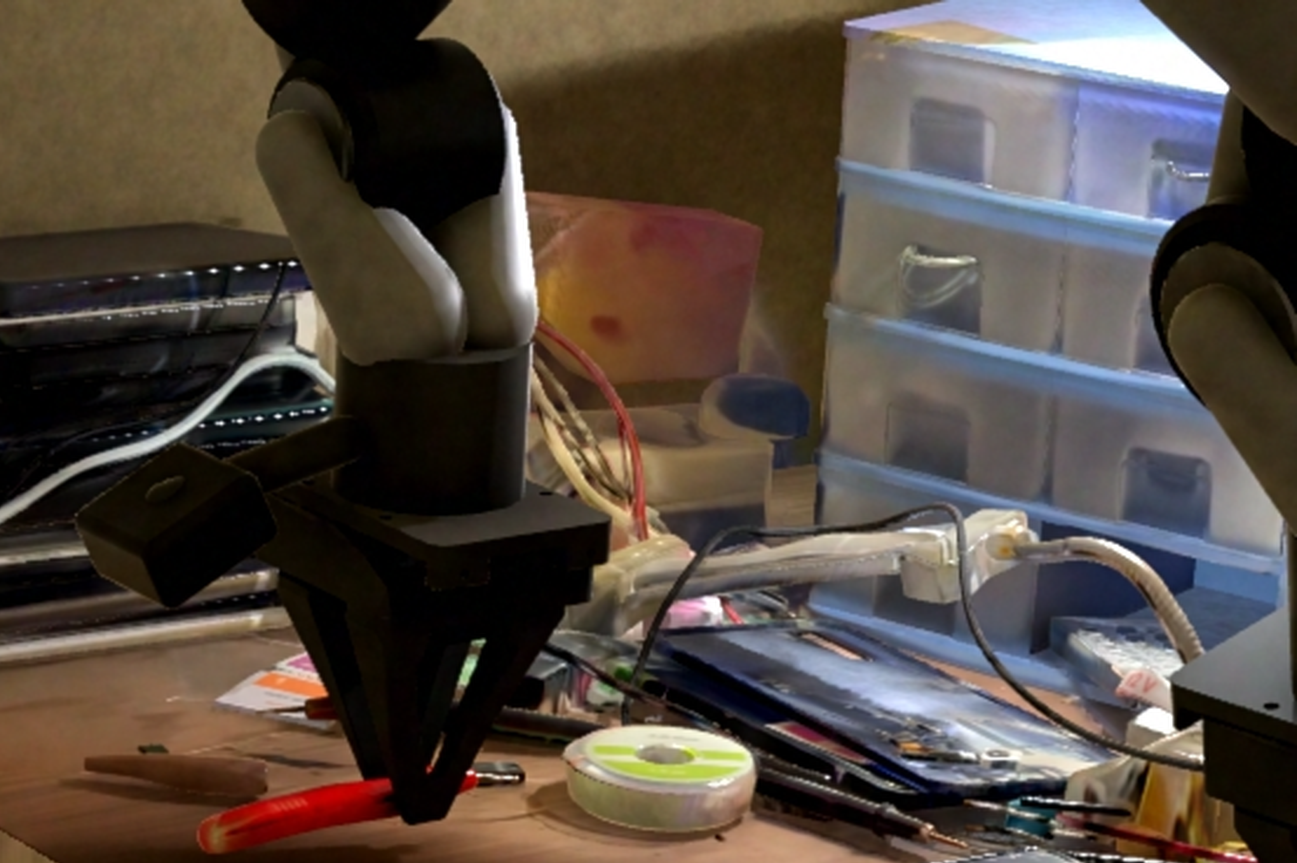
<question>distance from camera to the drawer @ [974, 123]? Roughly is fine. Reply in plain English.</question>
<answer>Close to 1.7 m.</answer>
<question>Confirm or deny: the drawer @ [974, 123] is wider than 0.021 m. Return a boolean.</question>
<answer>True</answer>
